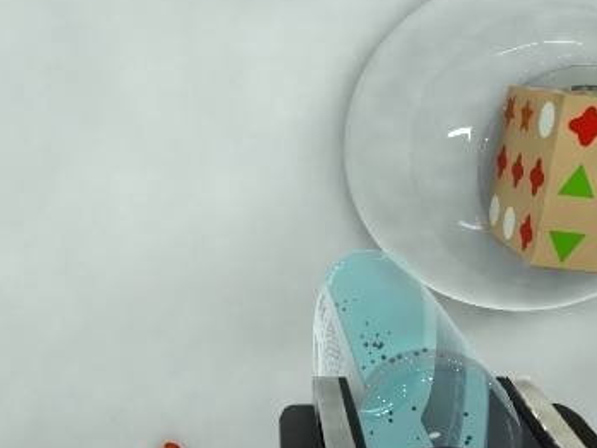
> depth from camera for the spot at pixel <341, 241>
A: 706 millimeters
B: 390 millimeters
B
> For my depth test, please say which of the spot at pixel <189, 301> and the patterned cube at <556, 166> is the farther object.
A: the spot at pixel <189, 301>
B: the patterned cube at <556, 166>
A
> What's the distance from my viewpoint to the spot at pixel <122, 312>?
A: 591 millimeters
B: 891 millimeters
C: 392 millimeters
C
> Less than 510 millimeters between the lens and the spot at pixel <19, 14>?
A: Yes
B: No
A
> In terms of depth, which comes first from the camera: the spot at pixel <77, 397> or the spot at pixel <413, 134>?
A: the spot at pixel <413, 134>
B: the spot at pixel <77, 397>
A
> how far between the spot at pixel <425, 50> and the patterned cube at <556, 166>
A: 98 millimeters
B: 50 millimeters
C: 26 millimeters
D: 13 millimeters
A
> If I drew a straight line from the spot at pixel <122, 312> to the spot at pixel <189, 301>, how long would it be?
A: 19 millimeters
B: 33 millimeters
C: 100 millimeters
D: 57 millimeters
B
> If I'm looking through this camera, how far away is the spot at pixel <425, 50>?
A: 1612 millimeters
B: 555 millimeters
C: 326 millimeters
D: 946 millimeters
C
